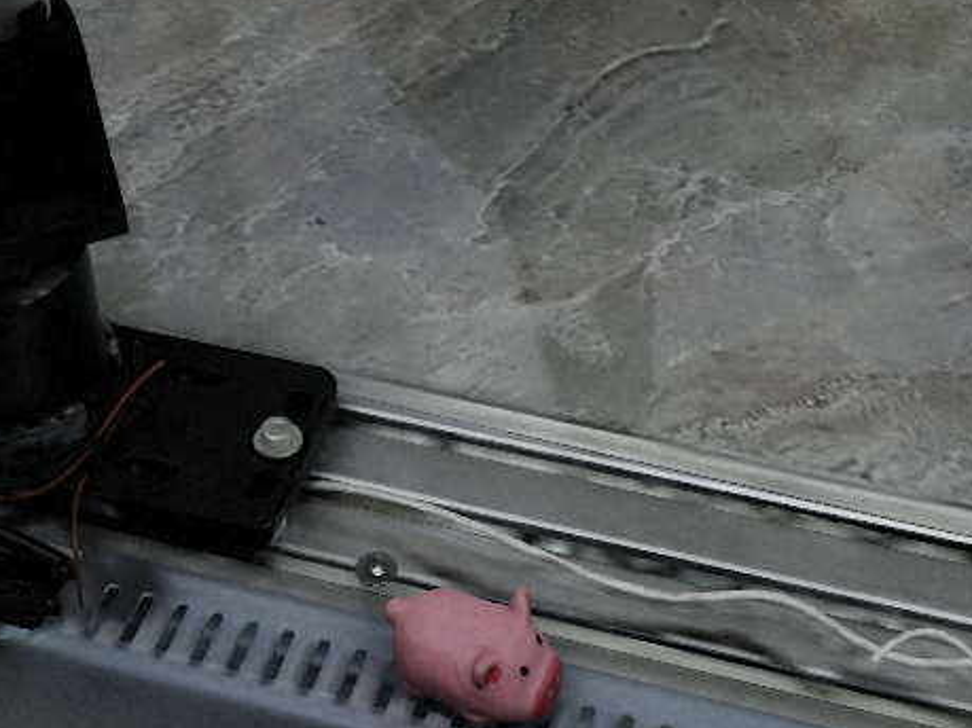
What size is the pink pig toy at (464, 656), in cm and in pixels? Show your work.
True size ≈ 4.3 cm
Edges: (396, 661), (552, 650)
Apparent size = √((552 − 396)² + (661 − 650)²) = 156 px
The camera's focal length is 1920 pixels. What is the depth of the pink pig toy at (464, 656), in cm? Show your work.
Depth = focal length × true size ÷ apparent size = 1920 × 4.3 ÷ 156 = 52.9 cm
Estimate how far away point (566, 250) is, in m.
0.670
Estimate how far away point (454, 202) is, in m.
0.691
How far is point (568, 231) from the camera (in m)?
0.677
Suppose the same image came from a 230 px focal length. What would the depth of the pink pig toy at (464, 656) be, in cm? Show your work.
Depth = focal length × true size ÷ apparent size = 230 × 4.3 ÷ 156 = 6.3 cm
